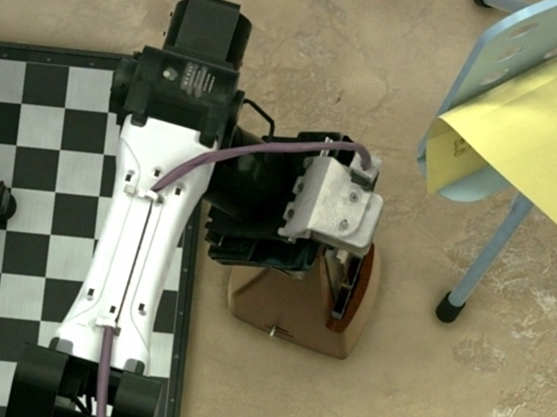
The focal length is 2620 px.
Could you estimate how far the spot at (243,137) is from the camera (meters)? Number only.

1.82

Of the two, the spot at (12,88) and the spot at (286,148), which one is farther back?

spot at (12,88)

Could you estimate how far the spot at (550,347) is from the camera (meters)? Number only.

2.12

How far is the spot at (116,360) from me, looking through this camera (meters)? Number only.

1.62

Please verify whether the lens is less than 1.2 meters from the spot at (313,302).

No

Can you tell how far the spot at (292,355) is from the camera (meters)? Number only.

2.10

